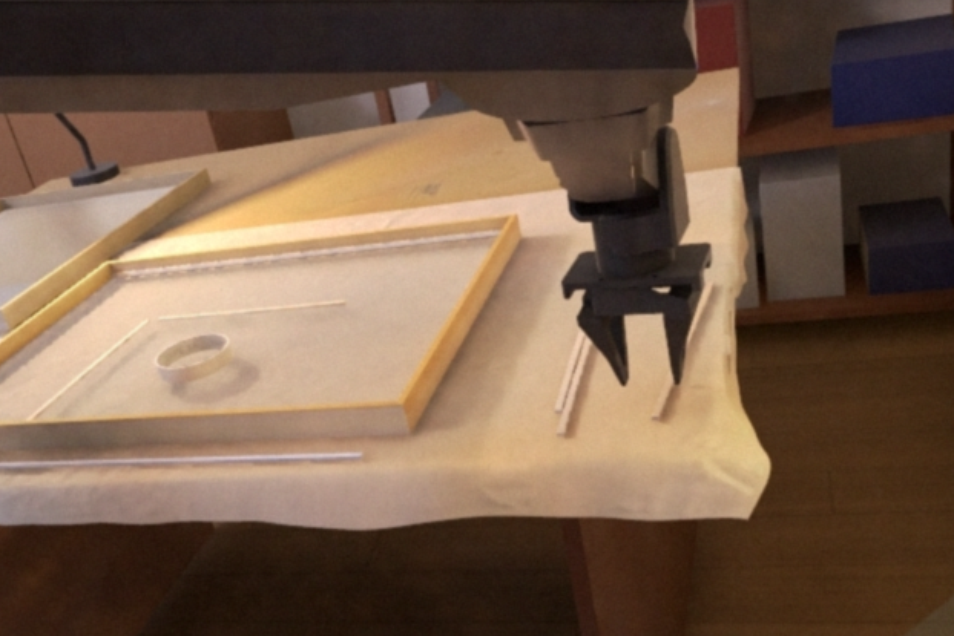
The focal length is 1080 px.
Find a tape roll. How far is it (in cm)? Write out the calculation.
Location: (192, 342)
Edge pixels: (158, 370), (231, 346)
Apparent span = √((231 − 158)² + (370 − 346)²) = 77 px
True span ≈ 7.9 cm
Distance from the camera = focal length × true span / apparent span = 1080 × 7.9 / 77 = 110.8 cm
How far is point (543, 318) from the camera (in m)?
1.082
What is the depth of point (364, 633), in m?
2.068
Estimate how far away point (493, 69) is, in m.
0.444
